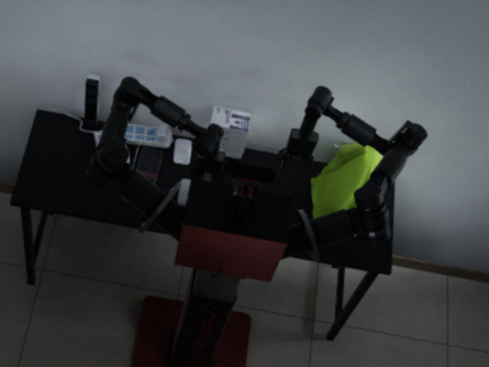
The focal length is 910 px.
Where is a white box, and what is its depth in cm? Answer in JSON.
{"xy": [225, 118], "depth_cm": 331.1}
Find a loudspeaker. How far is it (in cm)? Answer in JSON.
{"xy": [89, 115], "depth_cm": 339.2}
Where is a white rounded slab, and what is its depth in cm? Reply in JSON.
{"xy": [182, 158], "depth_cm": 341.3}
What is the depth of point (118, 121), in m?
2.932
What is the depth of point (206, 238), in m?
2.719
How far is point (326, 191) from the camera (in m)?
3.322
